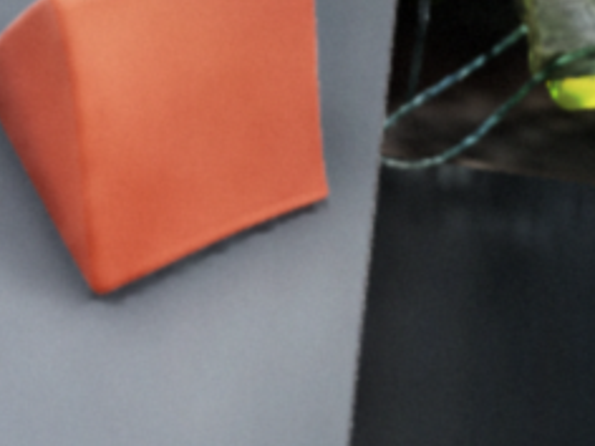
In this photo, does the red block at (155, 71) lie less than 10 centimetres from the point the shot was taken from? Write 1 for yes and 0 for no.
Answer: 0
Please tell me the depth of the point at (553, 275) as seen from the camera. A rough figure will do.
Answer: ~117 centimetres.
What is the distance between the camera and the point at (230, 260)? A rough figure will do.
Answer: ~31 centimetres.
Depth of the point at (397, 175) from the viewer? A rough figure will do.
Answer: ~120 centimetres.
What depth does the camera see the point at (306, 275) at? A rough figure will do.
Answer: ~31 centimetres.
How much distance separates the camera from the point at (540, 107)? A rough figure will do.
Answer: ~124 centimetres.
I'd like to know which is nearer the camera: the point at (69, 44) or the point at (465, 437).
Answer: The point at (69, 44).
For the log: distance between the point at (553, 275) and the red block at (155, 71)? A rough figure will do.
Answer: ~90 centimetres.
